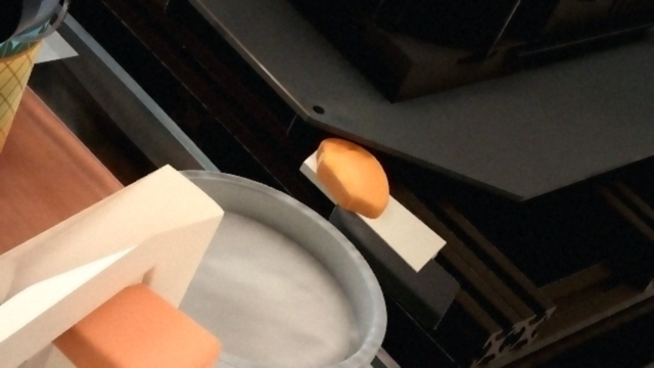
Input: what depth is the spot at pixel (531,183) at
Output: It's roughly 22.2 inches from the lens.
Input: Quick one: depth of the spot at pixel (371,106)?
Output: The depth is 22.0 inches.
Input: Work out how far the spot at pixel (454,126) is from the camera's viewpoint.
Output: Close to 22.5 inches.
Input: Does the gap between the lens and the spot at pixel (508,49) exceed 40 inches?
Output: no
